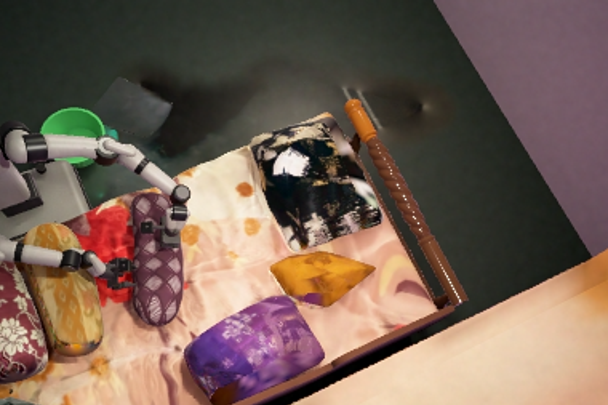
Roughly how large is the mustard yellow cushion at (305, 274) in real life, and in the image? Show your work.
Physical size ≈ 33.0 cm
Opposite edges: (270, 265), (353, 286)
Apparent size = √((353 − 270)² + (286 − 265)²) = 86 px
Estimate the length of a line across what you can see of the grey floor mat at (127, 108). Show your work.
Physical size ≈ 32.0 cm
Opposite edges: (102, 96), (159, 124)
Apparent size = √((159 − 102)² + (124 − 96)²) = 64 px
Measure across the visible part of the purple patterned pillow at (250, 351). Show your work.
Physical size ≈ 45.6 cm
Opposite edges: (193, 380), (307, 323)
Apparent size = √((307 − 193)² + (380 − 323)²) = 127 px
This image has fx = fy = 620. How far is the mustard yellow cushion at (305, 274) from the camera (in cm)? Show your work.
Depth = focal length × physical size / apparent size = 620 × 33.0 / 86 = 237.9 cm
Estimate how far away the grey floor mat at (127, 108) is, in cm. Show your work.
Depth = focal length × physical size / apparent size = 620 × 32.0 / 64 = 310.0 cm
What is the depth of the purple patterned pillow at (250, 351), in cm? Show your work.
Depth = focal length × physical size / apparent size = 620 × 45.6 / 127 = 222.6 cm
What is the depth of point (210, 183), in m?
2.511
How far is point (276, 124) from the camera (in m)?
3.144
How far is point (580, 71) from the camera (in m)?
2.707
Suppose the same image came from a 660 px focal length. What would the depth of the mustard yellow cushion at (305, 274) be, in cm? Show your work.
Depth = focal length × physical size / apparent size = 660 × 33.0 / 86 = 253.3 cm
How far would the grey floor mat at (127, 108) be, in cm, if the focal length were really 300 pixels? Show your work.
Depth = focal length × physical size / apparent size = 300 × 32.0 / 64 = 150.0 cm
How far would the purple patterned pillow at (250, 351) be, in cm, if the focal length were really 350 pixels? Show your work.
Depth = focal length × physical size / apparent size = 350 × 45.6 / 127 = 125.7 cm
